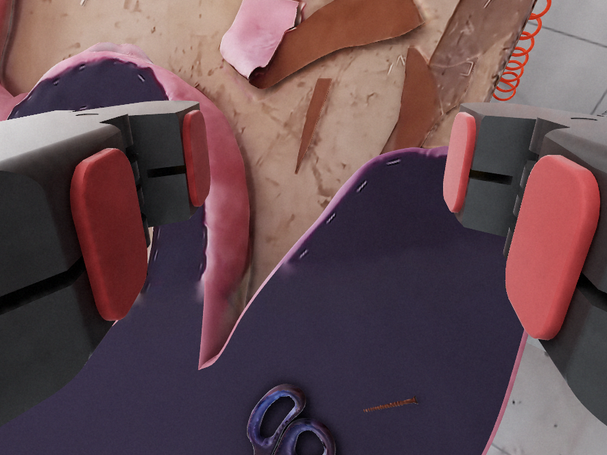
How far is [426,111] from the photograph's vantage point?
387 mm

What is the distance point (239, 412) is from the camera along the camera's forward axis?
1.225 feet

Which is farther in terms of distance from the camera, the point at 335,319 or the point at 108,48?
the point at 108,48

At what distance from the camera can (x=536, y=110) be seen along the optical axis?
13.4 centimetres

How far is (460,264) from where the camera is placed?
0.295 metres

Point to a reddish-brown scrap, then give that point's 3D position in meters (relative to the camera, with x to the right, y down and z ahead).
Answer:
(444, 86), at (0.137, -0.136, 0.381)

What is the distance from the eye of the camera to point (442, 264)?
301 millimetres

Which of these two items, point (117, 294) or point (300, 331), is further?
point (300, 331)

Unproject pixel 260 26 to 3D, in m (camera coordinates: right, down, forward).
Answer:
(-0.050, -0.229, 0.448)

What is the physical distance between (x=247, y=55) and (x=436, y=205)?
28.0cm

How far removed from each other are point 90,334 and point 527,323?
3.42 inches

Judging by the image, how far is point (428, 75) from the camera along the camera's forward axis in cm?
38.6

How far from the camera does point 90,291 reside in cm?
7.3

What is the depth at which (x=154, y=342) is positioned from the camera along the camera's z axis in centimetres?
41.5

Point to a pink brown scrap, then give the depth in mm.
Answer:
(280, 50), 441 mm

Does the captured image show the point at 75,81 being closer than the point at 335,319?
No

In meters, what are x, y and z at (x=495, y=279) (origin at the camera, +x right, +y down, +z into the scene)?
(0.142, 0.039, 0.285)

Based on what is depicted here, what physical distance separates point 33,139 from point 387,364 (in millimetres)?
302

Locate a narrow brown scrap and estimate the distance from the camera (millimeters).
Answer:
[313, 109], 433 millimeters
